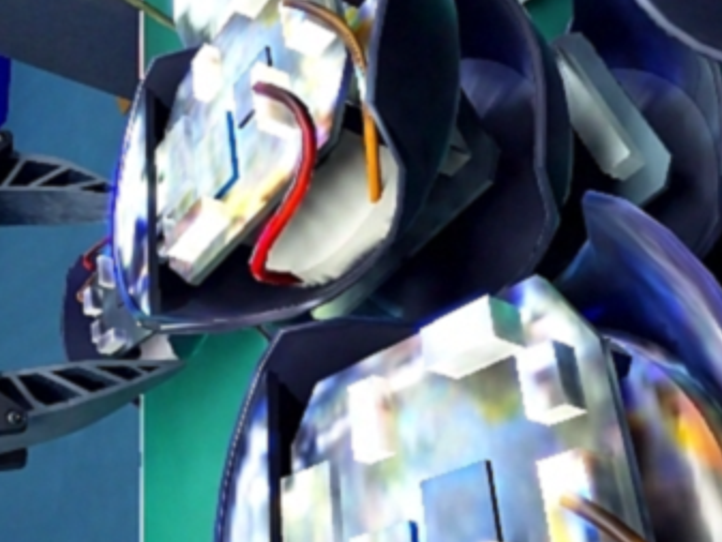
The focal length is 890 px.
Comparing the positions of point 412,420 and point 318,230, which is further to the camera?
point 318,230

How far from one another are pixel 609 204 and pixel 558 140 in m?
0.055

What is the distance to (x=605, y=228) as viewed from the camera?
4.01 inches

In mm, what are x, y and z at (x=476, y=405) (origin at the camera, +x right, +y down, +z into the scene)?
(13, 16, 107)

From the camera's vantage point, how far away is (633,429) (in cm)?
10.8

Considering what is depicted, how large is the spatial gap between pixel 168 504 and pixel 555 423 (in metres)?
0.302

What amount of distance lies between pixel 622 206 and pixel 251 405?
2.55 inches

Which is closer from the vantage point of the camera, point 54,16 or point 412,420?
point 412,420

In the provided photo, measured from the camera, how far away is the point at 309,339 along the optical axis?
5.30 inches

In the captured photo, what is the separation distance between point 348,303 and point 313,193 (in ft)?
0.097

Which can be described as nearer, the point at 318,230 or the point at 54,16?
the point at 318,230

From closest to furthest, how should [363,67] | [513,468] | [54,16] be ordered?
[513,468], [363,67], [54,16]

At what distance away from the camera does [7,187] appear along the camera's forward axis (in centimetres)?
31.6

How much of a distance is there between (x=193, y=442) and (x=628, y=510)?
0.296m

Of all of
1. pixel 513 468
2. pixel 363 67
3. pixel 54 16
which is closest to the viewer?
pixel 513 468

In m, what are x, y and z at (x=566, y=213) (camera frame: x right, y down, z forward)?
(0.041, -0.012, 0.186)

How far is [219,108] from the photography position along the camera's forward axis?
0.154 metres

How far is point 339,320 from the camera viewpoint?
0.443ft

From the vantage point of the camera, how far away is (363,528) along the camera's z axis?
0.115 meters

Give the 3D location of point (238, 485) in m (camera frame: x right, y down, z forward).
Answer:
(-0.018, 0.031, 0.131)

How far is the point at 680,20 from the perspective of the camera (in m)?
0.135

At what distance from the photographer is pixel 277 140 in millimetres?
134

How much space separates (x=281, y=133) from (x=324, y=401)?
0.039 metres
